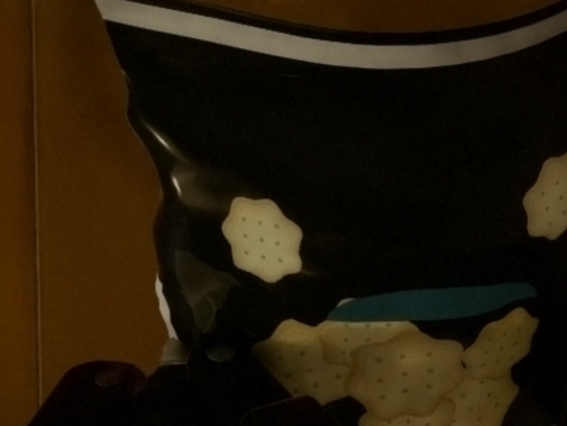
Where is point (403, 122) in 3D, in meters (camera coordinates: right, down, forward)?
(0.020, -0.015, 0.120)

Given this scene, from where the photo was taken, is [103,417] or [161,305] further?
[161,305]

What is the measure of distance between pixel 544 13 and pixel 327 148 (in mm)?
42

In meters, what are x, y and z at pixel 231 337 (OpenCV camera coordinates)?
(-0.009, 0.023, 0.128)

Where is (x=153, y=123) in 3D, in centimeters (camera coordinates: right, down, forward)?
(-2.1, -1.5, 11.8)

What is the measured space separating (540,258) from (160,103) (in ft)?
0.232

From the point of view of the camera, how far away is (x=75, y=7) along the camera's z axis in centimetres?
18.4

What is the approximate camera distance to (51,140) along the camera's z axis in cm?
19.0

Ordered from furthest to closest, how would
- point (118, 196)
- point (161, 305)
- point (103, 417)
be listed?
point (118, 196), point (161, 305), point (103, 417)

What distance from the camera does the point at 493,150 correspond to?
0.121m

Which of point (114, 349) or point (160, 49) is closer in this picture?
point (160, 49)

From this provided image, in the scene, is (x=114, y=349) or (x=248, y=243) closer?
(x=248, y=243)

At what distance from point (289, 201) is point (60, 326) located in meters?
0.114

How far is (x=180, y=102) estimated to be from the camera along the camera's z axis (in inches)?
4.68

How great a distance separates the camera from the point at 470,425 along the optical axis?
138 millimetres

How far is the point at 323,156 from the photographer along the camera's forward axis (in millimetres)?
119

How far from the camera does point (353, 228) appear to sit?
118mm

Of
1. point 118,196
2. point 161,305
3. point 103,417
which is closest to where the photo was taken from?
point 103,417

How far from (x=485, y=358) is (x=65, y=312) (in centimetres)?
12.5

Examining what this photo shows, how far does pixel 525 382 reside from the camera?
13.8 centimetres

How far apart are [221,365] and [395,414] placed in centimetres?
3.9

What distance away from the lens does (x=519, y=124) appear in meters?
0.123

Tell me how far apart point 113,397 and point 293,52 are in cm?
6.2
